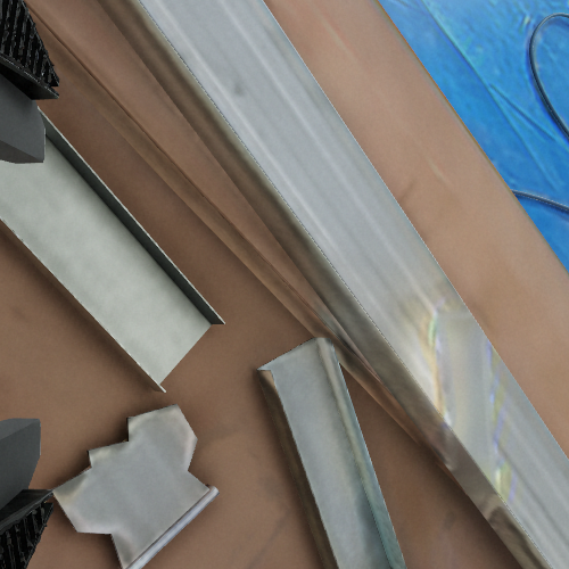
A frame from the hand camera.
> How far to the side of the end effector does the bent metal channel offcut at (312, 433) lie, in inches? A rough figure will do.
right 2 inches
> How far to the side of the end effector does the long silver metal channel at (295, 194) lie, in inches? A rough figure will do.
right 2 inches
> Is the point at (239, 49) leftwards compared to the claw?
no
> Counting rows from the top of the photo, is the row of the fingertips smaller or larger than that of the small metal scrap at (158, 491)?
smaller
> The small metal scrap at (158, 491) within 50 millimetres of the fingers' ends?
no
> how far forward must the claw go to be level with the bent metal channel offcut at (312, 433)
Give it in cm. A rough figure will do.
14 centimetres
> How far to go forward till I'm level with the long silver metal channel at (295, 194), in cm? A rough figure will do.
10 centimetres
